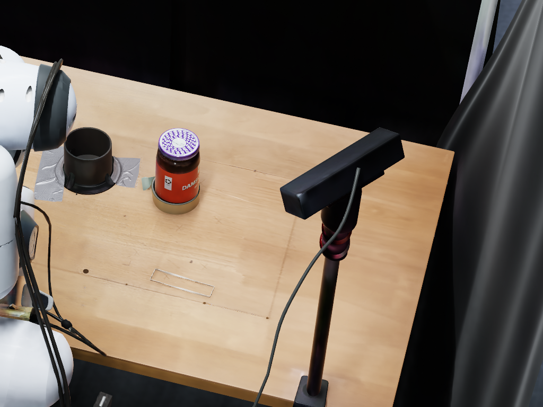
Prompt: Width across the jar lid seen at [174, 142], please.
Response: 0.07 m

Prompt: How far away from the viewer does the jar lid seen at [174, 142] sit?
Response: 2.76 m

